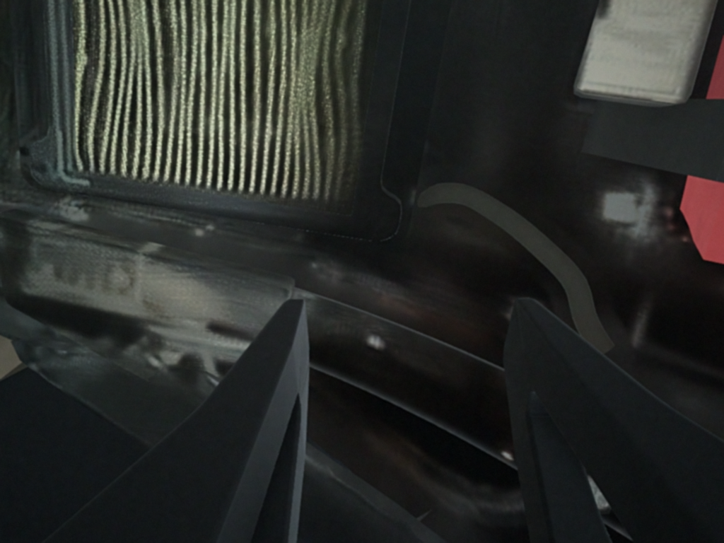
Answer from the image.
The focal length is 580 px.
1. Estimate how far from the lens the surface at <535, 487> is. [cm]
8.4
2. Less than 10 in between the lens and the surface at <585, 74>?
Yes.
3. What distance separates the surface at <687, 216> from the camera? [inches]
7.5
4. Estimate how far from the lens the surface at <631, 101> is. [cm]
16.8
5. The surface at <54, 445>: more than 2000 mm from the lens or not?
No.
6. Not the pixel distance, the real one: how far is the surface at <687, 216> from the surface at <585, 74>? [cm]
6.6
